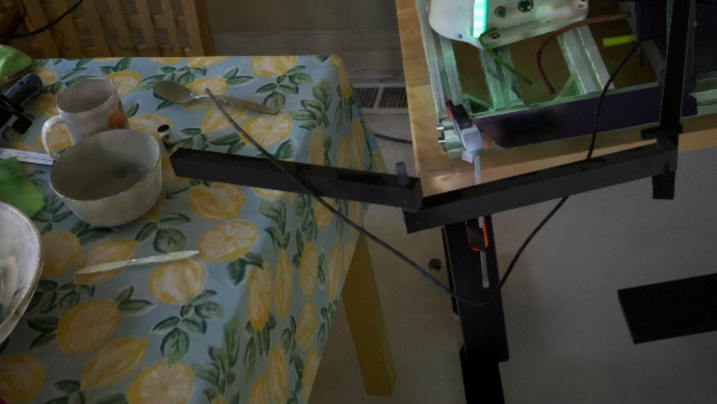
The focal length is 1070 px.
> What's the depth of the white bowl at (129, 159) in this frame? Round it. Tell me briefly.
The camera sees the white bowl at (129, 159) at a depth of 1.4 metres.
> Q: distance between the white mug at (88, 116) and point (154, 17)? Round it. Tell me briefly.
The Euclidean distance from the white mug at (88, 116) to point (154, 17) measures 0.7 metres.
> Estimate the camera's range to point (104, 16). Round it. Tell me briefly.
Looking through the camera, point (104, 16) is about 2.1 metres away.
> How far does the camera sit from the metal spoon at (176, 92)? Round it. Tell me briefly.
From the viewpoint of this photo, the metal spoon at (176, 92) is 1.6 metres away.
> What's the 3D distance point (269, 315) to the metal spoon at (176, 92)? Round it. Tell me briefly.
The metal spoon at (176, 92) lies at a distance from point (269, 315) of about 0.4 metres.
